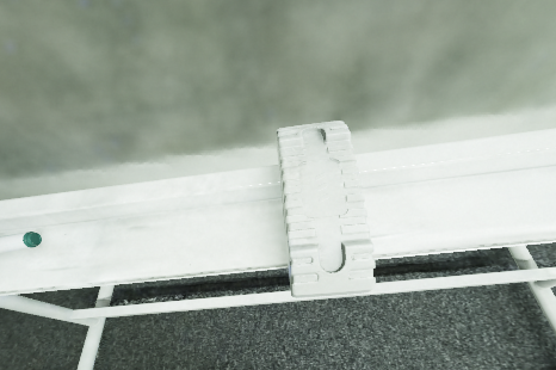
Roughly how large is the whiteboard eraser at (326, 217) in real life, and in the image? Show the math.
Actual size ~ 12.9 cm
Endpoints: (317, 123), (334, 295)
Apparent size = sqrt((334 - 317)**2 + (295 - 123)**2) = 173 px
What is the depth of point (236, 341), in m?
0.822
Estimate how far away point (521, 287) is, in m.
0.795
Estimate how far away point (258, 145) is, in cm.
60.0
